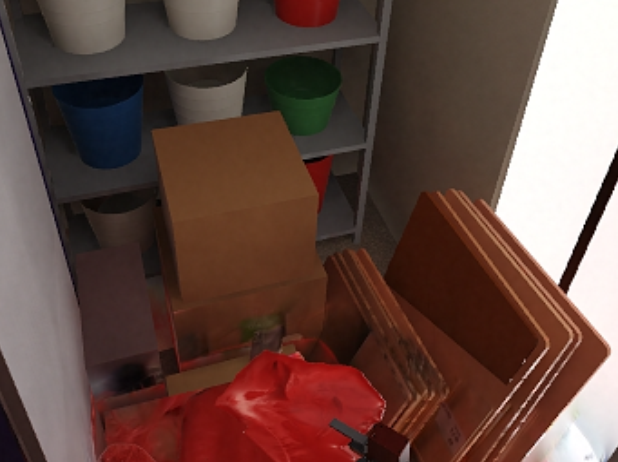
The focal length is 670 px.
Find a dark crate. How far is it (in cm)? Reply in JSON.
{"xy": [100, 290], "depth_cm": 201.5}
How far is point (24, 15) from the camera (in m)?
2.270
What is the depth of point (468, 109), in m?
2.206
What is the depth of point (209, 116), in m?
2.383
